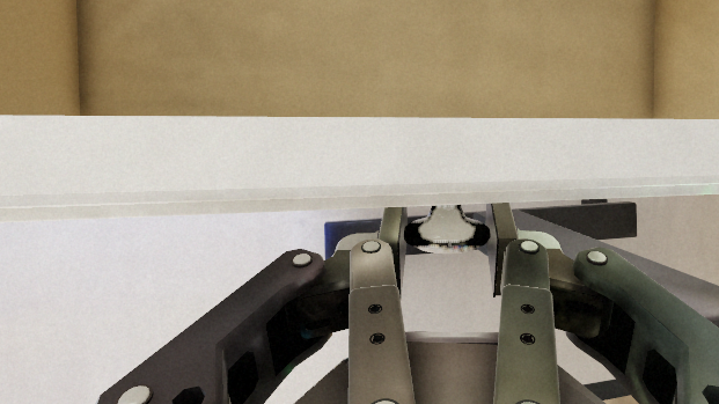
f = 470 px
Comparing how far the surface at (125, 15) and the surface at (562, 188) are from the camera, the nearer is the surface at (562, 188).
The real-world distance between the surface at (562, 188) and the surface at (215, 322) is approximately 8.3 centimeters.
The depth of the surface at (215, 322) is 11.6 centimeters.
Of the surface at (205, 167) and the surface at (393, 103), the lower depth value goes to the surface at (205, 167).
Measured point to point, the surface at (125, 15) and the surface at (205, 167) are 14.0 centimeters apart.
